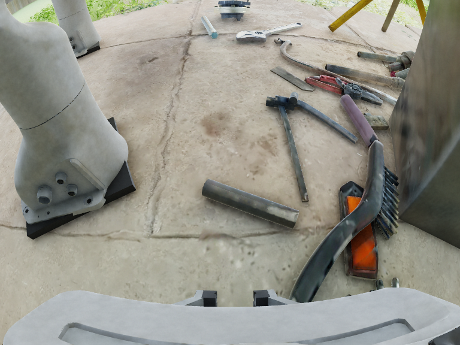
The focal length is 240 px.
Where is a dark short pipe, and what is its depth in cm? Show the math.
Pixel: (267, 212)
Opposite edges: (203, 187), (297, 220)
Apparent size = √((297 - 203)² + (220 - 187)²) = 100 px
True size ≈ 12.7 cm
Depth = focal length · true size / apparent size = 240 · 12.7 / 100 = 30.5 cm
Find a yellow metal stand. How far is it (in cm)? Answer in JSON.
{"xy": [362, 5], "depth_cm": 57.1}
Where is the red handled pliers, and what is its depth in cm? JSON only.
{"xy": [329, 88], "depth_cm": 46.0}
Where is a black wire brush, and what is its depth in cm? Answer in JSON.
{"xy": [323, 263], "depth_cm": 23.6}
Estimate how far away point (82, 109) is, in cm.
24.0
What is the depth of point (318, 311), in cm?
9.2
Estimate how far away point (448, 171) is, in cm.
19.5
